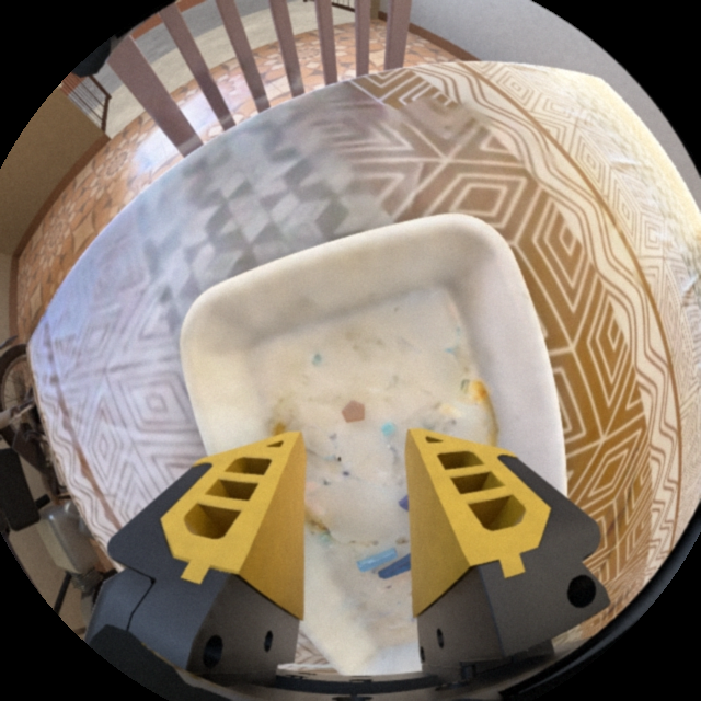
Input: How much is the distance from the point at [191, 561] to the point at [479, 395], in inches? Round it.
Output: 5 inches or so.
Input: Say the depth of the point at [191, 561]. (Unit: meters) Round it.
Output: 0.03 meters.
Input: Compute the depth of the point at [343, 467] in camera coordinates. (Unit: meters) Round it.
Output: Approximately 0.12 meters.
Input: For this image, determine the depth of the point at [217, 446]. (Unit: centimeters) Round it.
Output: Estimated at 10 centimeters.
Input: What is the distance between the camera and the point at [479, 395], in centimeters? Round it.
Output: Roughly 12 centimeters from the viewpoint.
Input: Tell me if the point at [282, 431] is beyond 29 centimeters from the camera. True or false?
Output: False.
